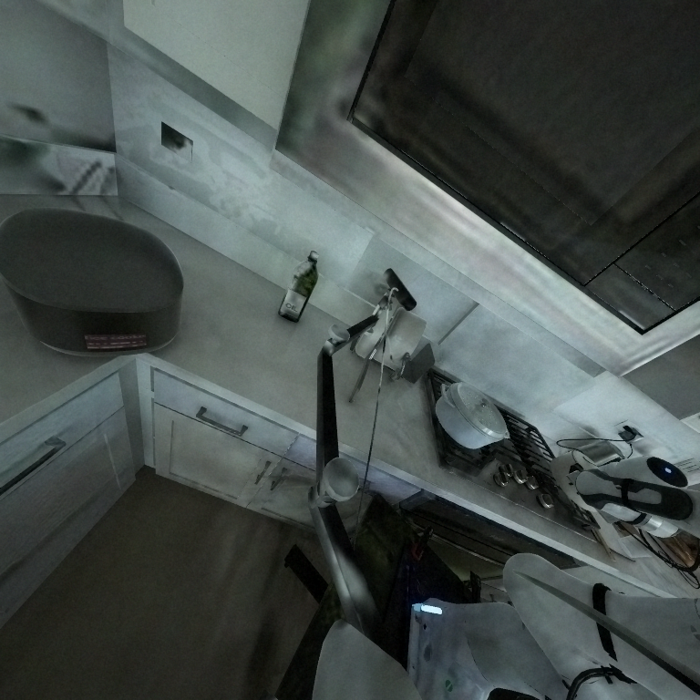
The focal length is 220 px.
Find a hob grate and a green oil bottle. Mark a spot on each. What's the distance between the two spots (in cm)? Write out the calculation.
Hob grate: at (594, 523), depth ≈ 87.8 cm
Green oil bottle: at (300, 282), depth ≈ 81.7 cm
Offset in the image plane ≈ 148.0 cm
Depth offset = 87.8 − 81.7 = 6.1 cm
Distance = √(offset in the image plane² + depth offset²) = √(148.0² + 6.1²) = 148.1 cm
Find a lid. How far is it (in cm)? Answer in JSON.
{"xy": [480, 412], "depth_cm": 81.5}
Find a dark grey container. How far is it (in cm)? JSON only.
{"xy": [121, 280], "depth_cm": 44.0}
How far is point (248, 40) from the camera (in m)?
0.469
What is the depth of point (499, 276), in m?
0.376
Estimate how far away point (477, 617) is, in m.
0.479
